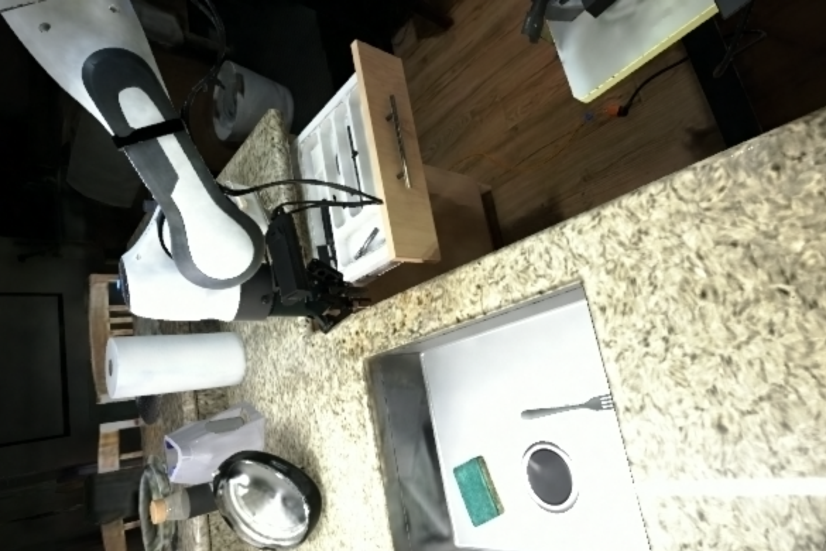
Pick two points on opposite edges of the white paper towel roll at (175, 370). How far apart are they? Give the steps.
Physical size: about 13.8 cm
Edge pixels: (174, 335), (176, 391)
Apparent size = sqrt((176 - 174)^2 + (391 - 335)^2) = 56 px
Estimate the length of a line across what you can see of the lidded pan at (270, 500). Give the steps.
Physical size: about 23.0 cm
Edge pixels: (227, 457), (307, 538)
Apparent size = sqrt((307 - 227)^2 + (538 - 457)^2) = 114 px
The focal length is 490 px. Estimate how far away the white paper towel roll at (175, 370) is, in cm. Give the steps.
Distance from the camera = focal length * physical size / apparent size = 490 * 13.8 / 56 = 120.8 cm
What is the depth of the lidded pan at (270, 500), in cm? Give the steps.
Distance from the camera = focal length * physical size / apparent size = 490 * 23.0 / 114 = 98.9 cm
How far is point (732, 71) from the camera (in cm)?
114.4
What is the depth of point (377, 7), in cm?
218.6
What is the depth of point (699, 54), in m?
1.195
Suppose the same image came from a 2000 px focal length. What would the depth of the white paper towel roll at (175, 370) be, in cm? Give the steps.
Distance from the camera = focal length * physical size / apparent size = 2000 * 13.8 / 56 = 492.9 cm
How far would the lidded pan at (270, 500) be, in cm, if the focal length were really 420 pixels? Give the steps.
Distance from the camera = focal length * physical size / apparent size = 420 * 23.0 / 114 = 84.7 cm
